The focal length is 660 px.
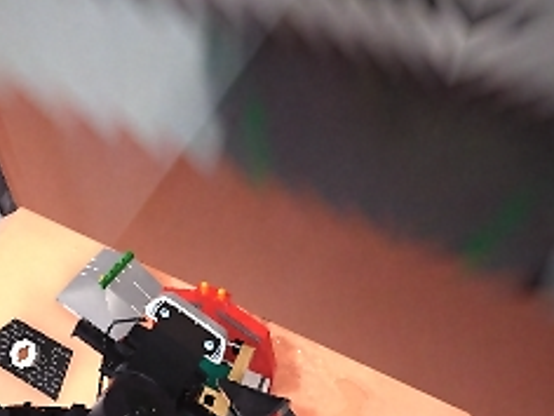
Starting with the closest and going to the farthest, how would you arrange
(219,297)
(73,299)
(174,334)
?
(174,334) → (219,297) → (73,299)

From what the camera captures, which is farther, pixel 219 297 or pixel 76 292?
pixel 76 292

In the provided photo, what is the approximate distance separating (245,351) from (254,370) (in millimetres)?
67

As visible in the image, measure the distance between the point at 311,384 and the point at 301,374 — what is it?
17 millimetres

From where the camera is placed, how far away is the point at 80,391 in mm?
865

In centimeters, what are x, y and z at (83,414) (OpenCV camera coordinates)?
(-14.5, 15.6, 48.3)

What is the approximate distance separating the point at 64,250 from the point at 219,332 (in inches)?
20.69

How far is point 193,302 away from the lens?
29.48 inches

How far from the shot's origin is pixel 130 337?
0.606 meters

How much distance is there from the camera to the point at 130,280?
93.3 centimetres

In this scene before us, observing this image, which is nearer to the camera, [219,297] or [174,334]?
[174,334]

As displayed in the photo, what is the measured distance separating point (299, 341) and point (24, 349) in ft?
1.263

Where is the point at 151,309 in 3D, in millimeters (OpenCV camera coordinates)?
(-107, 86, 552)

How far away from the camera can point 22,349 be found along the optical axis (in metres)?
0.892

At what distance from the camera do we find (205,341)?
1.795 feet

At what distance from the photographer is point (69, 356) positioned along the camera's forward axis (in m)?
0.889

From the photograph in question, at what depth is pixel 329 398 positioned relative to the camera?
0.897 metres
